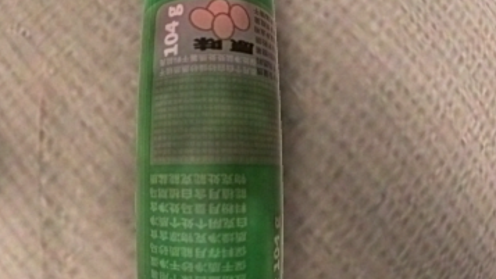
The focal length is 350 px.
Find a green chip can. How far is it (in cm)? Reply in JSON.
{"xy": [192, 176], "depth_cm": 11.8}
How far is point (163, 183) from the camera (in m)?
0.12
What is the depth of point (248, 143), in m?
0.12
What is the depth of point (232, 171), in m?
0.12
